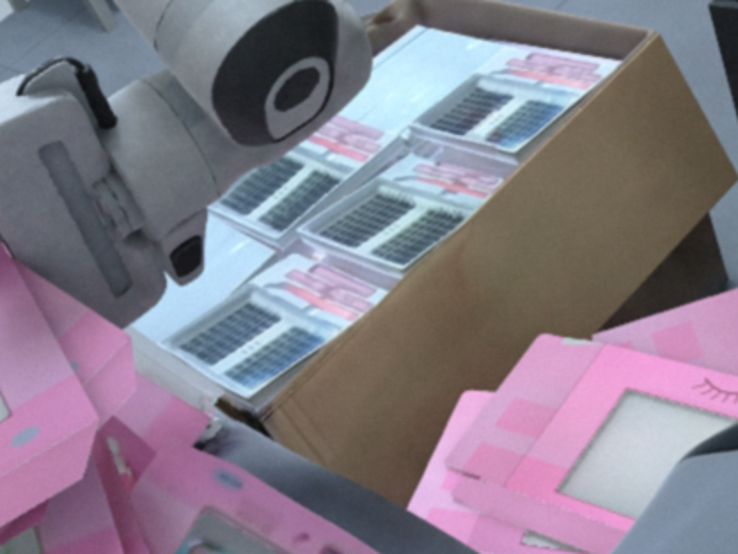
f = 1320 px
Checking: how far is the spot at pixel column 114, row 79 from my camera right now?

Approx. 257cm

If I'm looking through this camera, how far away is the spot at pixel column 87, row 302?

Approx. 82cm

Let me know the depth of the lash tray located at column 497, row 116.

Approx. 134cm

Estimate depth: the spot at pixel column 426, row 226.

Approx. 127cm

I want to know how far the spot at pixel column 190, row 341 is from the camera.

Approx. 125cm

